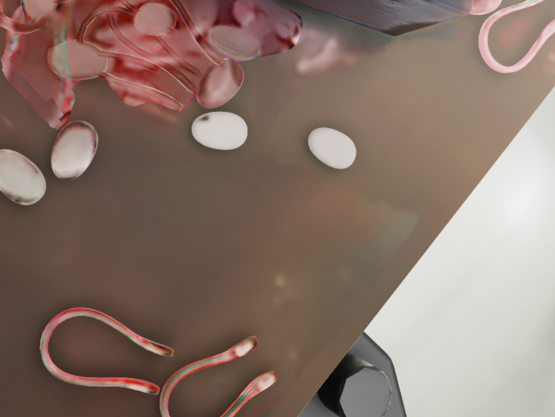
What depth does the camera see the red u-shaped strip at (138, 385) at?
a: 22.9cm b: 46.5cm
a
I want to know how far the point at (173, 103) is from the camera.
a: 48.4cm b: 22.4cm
b
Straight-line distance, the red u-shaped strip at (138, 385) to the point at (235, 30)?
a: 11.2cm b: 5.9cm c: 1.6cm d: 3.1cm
a
